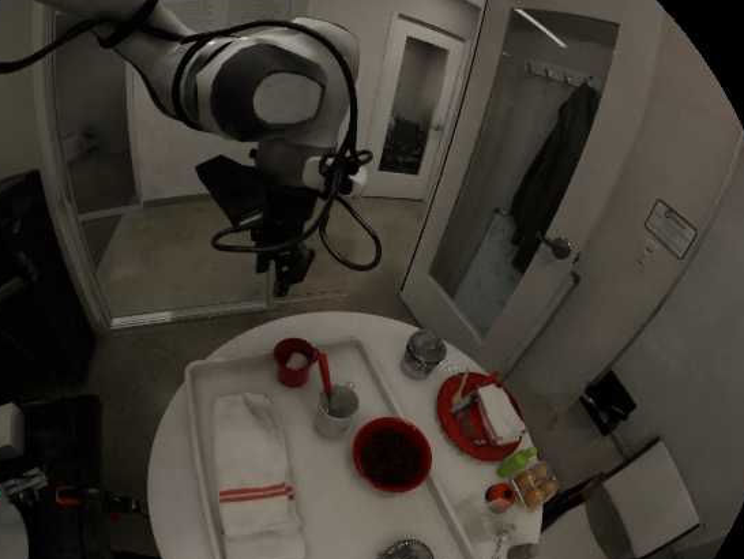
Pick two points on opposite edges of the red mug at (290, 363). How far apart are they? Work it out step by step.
Actual size ~ 11.1 cm
Edge pixels: (281, 384), (302, 339)
Size in the image = sqrt((302 - 281)**2 + (384 - 339)**2) = 50 px
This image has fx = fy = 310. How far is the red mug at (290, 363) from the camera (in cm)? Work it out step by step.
Distance = focal length * actual size / size in the image = 310 * 11.1 / 50 = 68.8 cm
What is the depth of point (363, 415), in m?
0.672
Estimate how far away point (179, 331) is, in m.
1.691
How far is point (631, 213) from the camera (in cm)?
73.9
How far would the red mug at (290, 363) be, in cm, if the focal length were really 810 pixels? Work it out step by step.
Distance = focal length * actual size / size in the image = 810 * 11.1 / 50 = 179.8 cm
